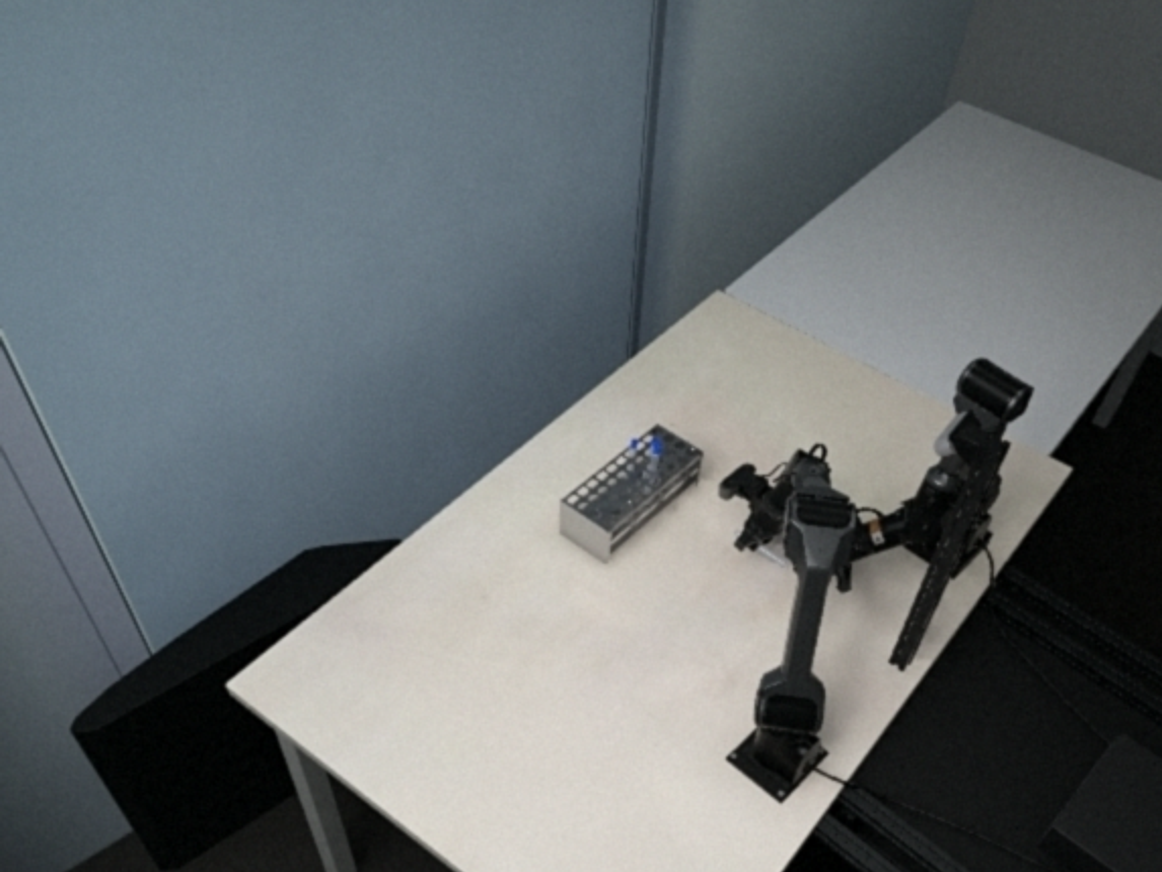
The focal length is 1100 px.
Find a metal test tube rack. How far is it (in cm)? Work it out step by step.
Position in the image: (627, 505)
Edges: (572, 541), (687, 442)
Span in the image = sqrt((687 - 572)^2 + (541 - 442)^2) = 152 px
Actual span: about 29.1 cm
Distance from the camera = focal length * actual span / span in the image = 1100 * 29.1 / 152 = 210.6 cm
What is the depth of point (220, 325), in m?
1.752
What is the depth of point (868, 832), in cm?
189.2
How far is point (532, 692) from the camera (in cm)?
175.8
